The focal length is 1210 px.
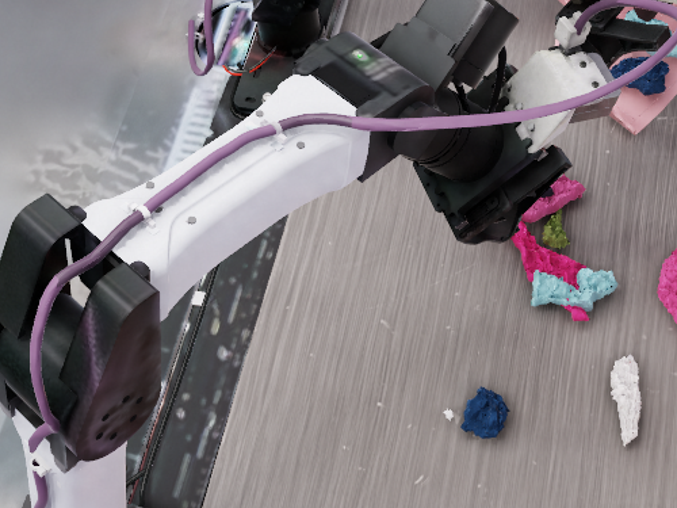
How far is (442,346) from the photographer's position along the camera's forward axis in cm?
108.5

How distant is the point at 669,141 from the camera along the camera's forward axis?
116.7cm

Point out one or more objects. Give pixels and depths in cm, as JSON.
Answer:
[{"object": "light blue paper scrap", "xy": [603, 281], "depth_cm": 107.7}, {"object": "dark blue paper scrap", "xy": [494, 412], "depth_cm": 102.9}, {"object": "white paper scrap", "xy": [631, 407], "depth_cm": 102.4}]

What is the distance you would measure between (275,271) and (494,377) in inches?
9.01

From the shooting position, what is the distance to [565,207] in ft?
3.746

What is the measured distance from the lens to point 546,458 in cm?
102.7

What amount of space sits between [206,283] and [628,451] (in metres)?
0.411

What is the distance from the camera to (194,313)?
1120 millimetres

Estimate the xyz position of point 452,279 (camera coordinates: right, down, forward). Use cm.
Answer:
(10.6, 2.4, 111.6)

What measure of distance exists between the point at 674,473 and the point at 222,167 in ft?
1.747

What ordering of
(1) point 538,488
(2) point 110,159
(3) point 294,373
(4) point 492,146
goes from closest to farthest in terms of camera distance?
(4) point 492,146 → (1) point 538,488 → (3) point 294,373 → (2) point 110,159

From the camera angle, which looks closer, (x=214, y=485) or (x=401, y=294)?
(x=214, y=485)

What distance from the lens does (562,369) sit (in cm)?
106.4

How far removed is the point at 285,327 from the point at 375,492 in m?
0.178

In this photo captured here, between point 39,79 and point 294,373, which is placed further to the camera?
point 39,79

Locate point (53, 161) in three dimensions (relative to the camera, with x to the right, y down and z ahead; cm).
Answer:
(-28.7, -9.3, 121.2)

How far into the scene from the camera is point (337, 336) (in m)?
1.098

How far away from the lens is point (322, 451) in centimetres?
104.6
